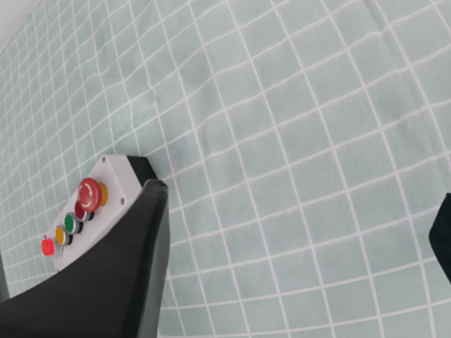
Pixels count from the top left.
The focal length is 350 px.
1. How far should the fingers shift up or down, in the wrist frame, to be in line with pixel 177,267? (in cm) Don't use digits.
down: twenty-two centimetres
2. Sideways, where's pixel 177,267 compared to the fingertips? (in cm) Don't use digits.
left: six centimetres
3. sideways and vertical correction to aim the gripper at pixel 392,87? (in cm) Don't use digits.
right: twelve centimetres, then up: one centimetre
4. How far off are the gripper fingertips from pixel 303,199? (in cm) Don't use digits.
nineteen centimetres
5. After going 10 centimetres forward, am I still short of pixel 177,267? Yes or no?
yes
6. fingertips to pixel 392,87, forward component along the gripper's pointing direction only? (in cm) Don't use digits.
sixteen centimetres
